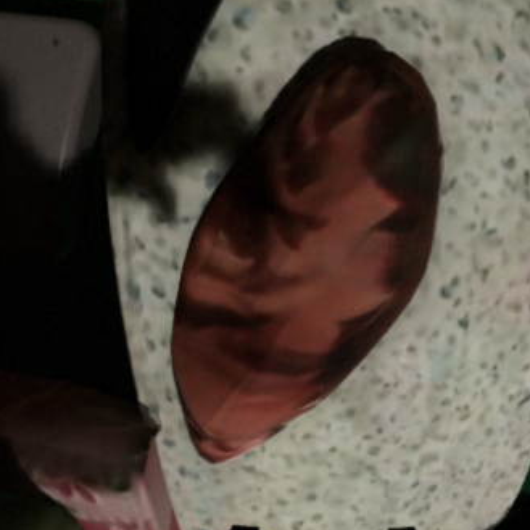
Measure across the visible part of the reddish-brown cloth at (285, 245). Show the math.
Real size ≈ 12.3 cm
Endpoints: (213, 191), (391, 325)
Size in the image = √((391 - 213)² + (325 - 191)²) = 223 px
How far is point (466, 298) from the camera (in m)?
0.27
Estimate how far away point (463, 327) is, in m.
0.28
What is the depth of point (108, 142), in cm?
21.2
